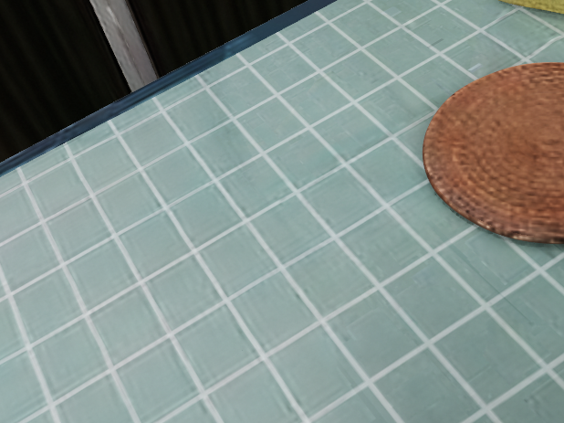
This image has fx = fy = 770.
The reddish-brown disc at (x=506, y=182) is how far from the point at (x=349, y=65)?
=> My estimate is 0.172 m.
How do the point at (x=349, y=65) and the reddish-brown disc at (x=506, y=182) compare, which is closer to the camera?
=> Should be the reddish-brown disc at (x=506, y=182).
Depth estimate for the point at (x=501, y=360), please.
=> Its depth is about 0.403 m.
